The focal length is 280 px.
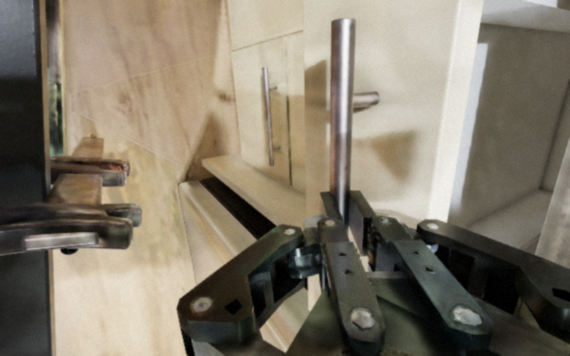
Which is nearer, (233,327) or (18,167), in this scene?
(233,327)

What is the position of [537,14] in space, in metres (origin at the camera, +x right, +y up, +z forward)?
(0.211, 0.137, 0.235)

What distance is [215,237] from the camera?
572 mm

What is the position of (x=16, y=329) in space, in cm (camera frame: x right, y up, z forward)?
(-12.0, -6.8, 12.5)

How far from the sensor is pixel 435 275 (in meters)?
0.085

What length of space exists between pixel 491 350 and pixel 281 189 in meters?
0.562

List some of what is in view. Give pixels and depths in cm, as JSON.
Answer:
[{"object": "drawer", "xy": [265, 76], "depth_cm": 55.8}]

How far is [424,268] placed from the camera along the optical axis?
0.088m

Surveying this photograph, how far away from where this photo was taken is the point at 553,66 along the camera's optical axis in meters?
0.370

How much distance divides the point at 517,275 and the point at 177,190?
35.25 inches

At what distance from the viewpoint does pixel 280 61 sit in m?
0.546

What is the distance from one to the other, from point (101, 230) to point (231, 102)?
85.9 cm

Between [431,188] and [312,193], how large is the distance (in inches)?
4.25

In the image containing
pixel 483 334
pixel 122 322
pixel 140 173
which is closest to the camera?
pixel 483 334

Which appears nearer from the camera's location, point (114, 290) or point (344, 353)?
point (344, 353)

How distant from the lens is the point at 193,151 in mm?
880

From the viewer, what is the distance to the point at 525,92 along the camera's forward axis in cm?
34.6

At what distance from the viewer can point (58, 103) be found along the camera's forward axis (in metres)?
0.626
